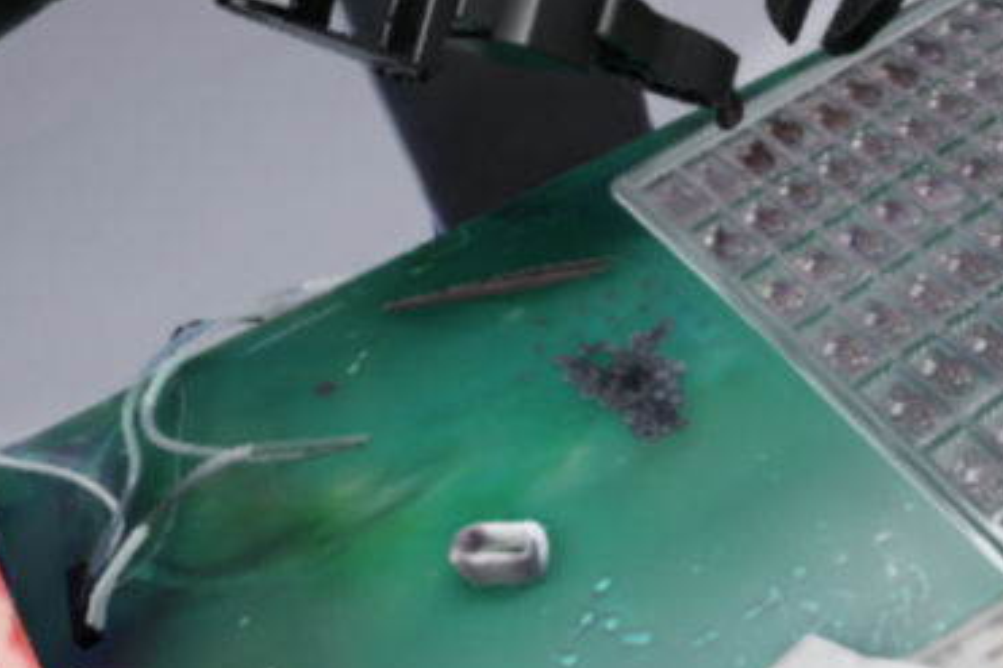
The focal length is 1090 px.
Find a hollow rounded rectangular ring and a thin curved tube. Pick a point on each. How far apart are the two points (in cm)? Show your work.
Hollow rounded rectangular ring: pixel (477, 563), depth ~ 47.2 cm
Thin curved tube: pixel (95, 607), depth ~ 49.8 cm
Offset in the image plane ~ 18.0 cm
Depth offset = 49.8 - 47.2 = 2.6 cm
Straight-line distance = sqrt(offset in the image plane**2 + depth offset**2) = sqrt(18.0**2 + 2.6**2) = 18.2 cm
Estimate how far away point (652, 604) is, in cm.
46.6
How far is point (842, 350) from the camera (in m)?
0.524
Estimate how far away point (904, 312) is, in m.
0.532
